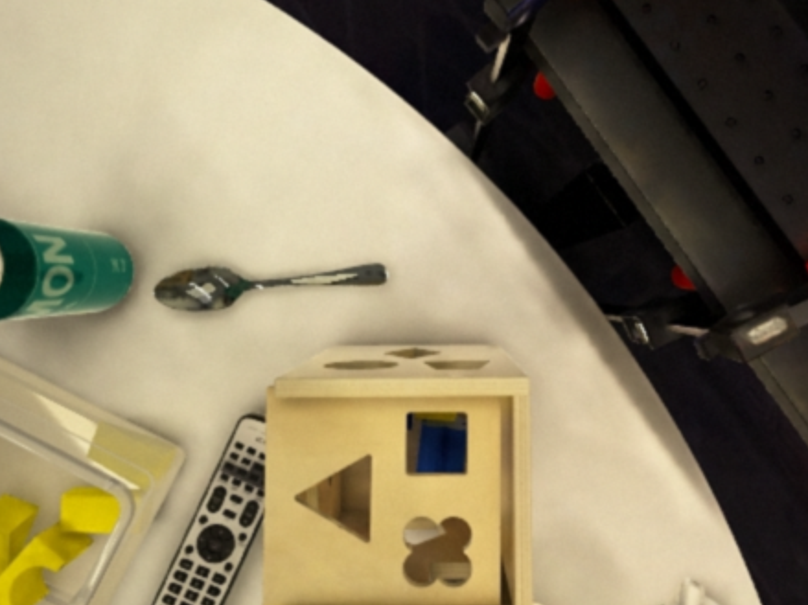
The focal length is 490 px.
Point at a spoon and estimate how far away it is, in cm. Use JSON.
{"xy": [205, 291], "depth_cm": 40.2}
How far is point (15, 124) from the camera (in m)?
0.408
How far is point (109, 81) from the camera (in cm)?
41.1
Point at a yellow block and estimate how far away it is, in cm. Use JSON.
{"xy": [10, 589], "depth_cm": 36.3}
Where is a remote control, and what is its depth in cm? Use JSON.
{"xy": [240, 515], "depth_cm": 38.0}
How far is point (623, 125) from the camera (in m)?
0.274
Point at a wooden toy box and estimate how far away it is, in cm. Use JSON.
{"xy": [321, 539], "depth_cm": 27.5}
